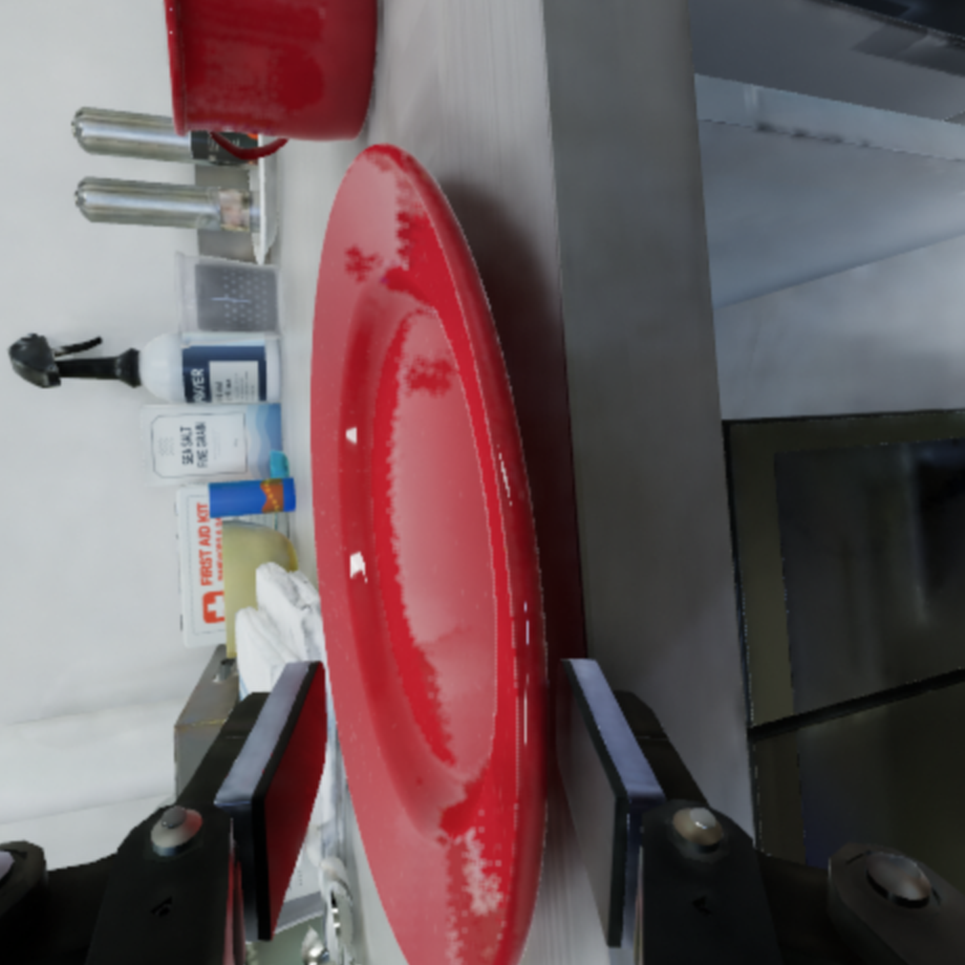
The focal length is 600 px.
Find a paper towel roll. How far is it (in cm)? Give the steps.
Position in the image: (103, 754)
Opposite edges: (71, 713), (89, 809)
Size in pixels = sqrt((89 - 71)^2 + (809 - 713)^2) = 98 px
Actual size: about 10.7 cm
Distance from the camera = focal length * actual size / size in pixels = 600 * 10.7 / 98 = 65.5 cm
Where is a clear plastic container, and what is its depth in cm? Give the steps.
Position in the image: (236, 315)
Opposite edges: (176, 298), (284, 298)
Size in pixels = 284 - 176 = 108 px
Actual size: about 11.3 cm
Distance from the camera = focal length * actual size / size in pixels = 600 * 11.3 / 108 = 62.8 cm
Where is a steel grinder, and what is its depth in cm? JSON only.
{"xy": [227, 208], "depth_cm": 73.9}
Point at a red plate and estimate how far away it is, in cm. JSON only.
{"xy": [422, 334], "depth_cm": 20.9}
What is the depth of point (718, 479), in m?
0.137
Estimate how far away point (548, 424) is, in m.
0.134
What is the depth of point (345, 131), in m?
0.280
